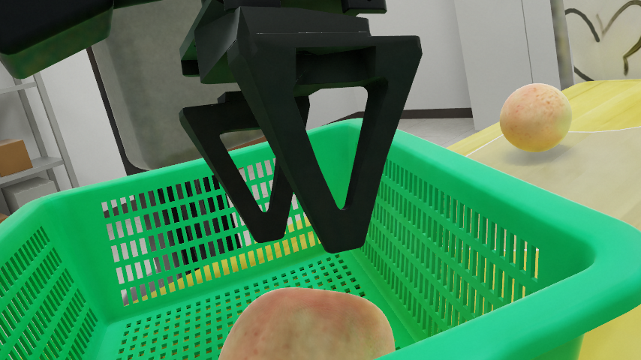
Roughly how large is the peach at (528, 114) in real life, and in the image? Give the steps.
Real size ~ 7.3 cm
Endpoints: (502, 106), (569, 128)
Size in pixels = sqrt((569 - 502)**2 + (128 - 106)**2) = 71 px
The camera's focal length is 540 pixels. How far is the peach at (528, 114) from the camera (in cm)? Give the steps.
Distance from the camera = focal length * real size / size in pixels = 540 * 7.3 / 71 = 55.5 cm
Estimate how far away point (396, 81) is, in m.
0.19
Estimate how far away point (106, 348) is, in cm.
37.2
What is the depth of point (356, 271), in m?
0.40
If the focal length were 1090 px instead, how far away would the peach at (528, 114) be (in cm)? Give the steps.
Distance from the camera = focal length * real size / size in pixels = 1090 * 7.3 / 71 = 112.1 cm
